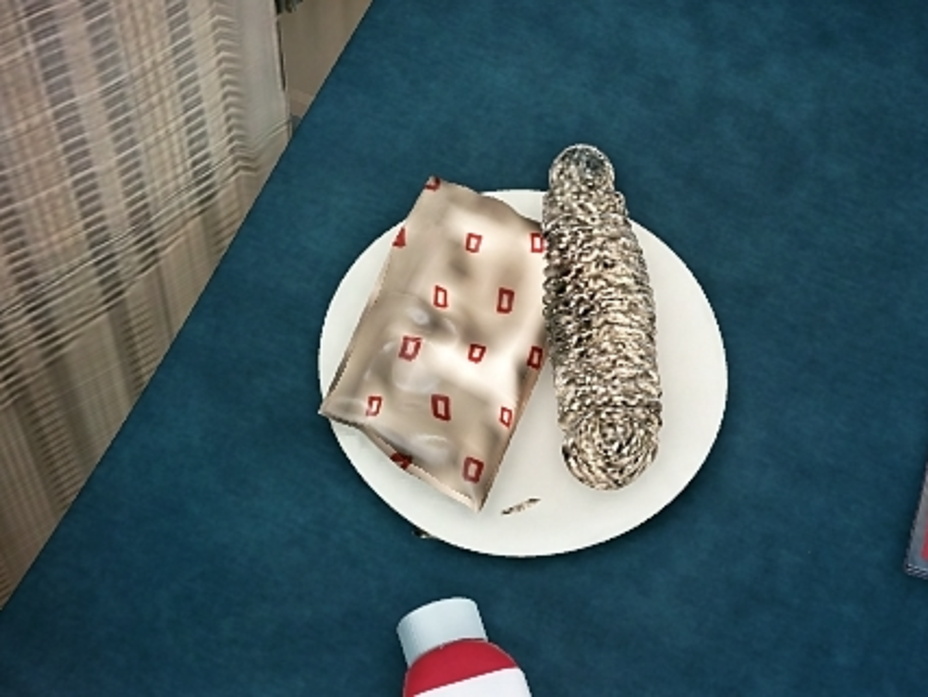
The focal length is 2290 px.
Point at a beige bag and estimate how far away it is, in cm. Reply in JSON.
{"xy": [458, 306], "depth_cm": 114.8}
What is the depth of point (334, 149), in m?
1.23
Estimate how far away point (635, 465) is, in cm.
112.8
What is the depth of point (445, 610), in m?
1.06
